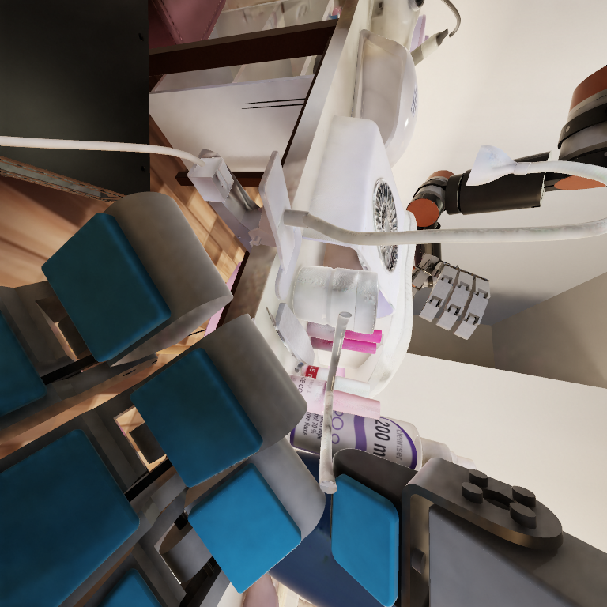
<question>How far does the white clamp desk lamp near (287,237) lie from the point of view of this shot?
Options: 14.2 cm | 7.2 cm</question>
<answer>14.2 cm</answer>
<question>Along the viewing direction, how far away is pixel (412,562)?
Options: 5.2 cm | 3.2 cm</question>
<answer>5.2 cm</answer>
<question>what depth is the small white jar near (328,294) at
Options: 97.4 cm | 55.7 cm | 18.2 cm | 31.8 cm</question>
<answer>18.2 cm</answer>
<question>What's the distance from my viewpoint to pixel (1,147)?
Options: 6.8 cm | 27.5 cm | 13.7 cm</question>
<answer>27.5 cm</answer>
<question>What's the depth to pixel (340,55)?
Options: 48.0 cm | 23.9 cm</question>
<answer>23.9 cm</answer>
